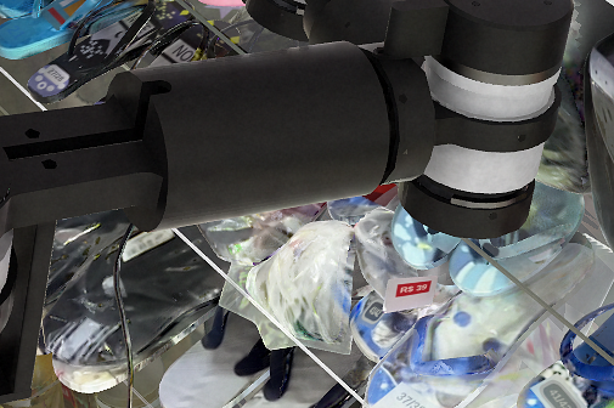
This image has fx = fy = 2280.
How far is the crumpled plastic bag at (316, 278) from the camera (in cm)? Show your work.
True size ≈ 10.5 cm
Edge pixels: (293, 234), (351, 345)
Size in pixels = sqrt((351 - 293)^2 + (345 - 234)^2) = 125 px
Distance from the camera = focal length * true size / size in pixels = 2280 * 10.5 / 125 = 191.5 cm
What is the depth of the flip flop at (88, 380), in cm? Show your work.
True size ≈ 3.0 cm
Edge pixels: (88, 393), (90, 364)
Size in pixels = sqrt((90 - 88)^2 + (393 - 364)^2) = 29 px
Distance from the camera = focal length * true size / size in pixels = 2280 * 3.0 / 29 = 235.9 cm
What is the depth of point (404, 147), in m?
1.170
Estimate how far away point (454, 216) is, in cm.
122.9
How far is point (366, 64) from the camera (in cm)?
116.2
